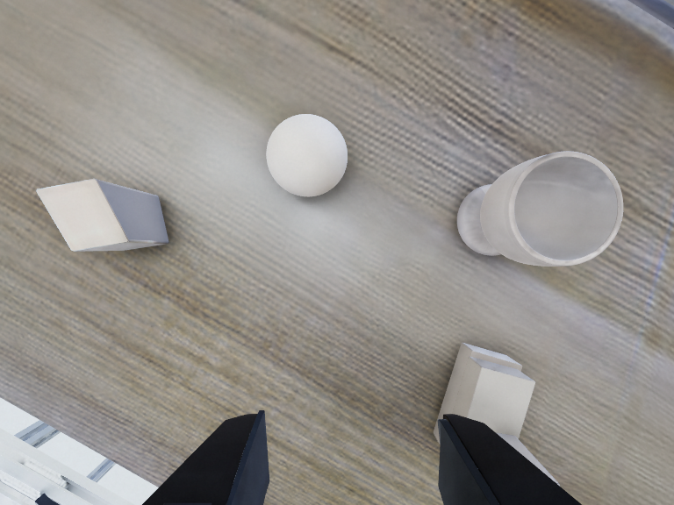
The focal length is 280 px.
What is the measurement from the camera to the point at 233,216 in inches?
6.86

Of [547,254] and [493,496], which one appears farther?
[547,254]

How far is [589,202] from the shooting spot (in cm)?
12.8

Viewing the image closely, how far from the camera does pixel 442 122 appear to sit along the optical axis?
17.2cm

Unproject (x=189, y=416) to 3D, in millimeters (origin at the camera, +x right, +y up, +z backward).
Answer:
(-93, -103, -178)

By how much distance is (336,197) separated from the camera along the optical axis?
17.4cm

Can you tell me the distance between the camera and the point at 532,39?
0.559 ft

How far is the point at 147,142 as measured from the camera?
6.81 inches

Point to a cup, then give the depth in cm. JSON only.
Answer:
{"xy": [580, 189], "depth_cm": 12.9}

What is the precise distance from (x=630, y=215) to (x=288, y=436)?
252mm

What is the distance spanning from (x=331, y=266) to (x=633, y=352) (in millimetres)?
195

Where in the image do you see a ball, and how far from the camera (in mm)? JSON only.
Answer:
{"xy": [307, 151], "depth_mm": 132}

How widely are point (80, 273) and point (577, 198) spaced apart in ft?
0.908

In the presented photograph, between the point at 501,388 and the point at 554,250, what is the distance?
0.245 feet

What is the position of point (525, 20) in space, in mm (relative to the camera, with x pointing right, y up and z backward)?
(113, 139, -170)

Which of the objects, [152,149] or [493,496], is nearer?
[493,496]

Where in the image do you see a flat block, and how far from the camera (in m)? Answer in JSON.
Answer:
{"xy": [476, 401], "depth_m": 0.147}

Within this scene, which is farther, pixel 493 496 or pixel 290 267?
pixel 290 267

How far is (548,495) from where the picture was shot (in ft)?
0.198

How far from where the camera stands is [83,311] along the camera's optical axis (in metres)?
0.176
